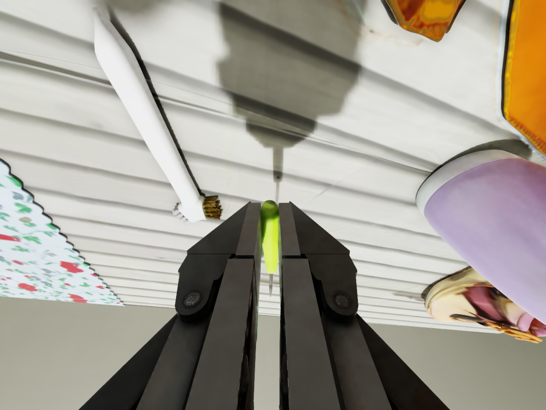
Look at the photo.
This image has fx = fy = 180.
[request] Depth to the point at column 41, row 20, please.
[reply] 10.7 cm or so.
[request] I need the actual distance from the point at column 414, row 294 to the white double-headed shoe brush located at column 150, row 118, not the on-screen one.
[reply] Somewhere around 53.1 cm.
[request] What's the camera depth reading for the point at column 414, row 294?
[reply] Roughly 38.7 cm.
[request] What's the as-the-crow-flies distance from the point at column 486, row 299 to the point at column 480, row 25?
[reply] Somewhere around 35.9 cm.
